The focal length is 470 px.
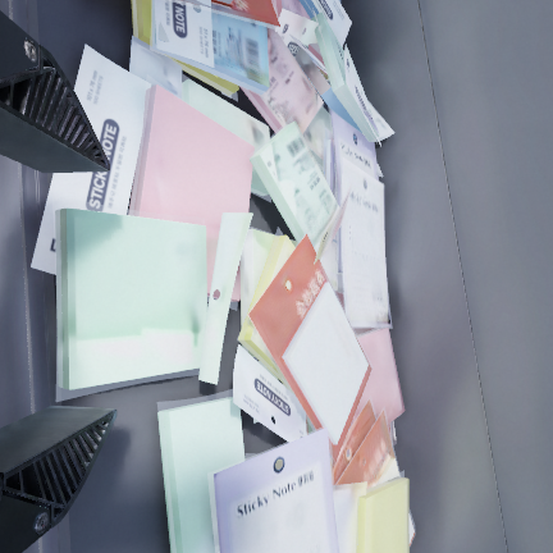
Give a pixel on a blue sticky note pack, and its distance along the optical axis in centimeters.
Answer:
[325, 0], 40.8 centimeters

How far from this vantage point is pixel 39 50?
13.9 cm

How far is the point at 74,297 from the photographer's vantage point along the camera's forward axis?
0.199m

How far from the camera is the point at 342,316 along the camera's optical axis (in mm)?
335

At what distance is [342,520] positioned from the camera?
295mm

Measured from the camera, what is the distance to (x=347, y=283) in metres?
0.362

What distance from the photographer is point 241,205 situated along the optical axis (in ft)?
0.971

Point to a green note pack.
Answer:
[163,318]

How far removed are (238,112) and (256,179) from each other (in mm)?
46

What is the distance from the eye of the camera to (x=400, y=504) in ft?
1.129

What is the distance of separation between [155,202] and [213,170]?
0.158 feet

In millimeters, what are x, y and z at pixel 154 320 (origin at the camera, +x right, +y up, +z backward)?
(-59, -21, -228)

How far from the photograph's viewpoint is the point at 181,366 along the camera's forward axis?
0.240 metres

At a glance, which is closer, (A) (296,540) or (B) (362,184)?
(A) (296,540)

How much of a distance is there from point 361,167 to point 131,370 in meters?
0.277

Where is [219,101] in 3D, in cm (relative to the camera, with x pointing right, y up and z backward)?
(-3.6, 11.2, -31.2)

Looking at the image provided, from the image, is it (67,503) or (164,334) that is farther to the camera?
(164,334)

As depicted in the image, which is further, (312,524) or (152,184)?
(312,524)

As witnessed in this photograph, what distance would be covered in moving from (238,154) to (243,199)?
1.08 inches
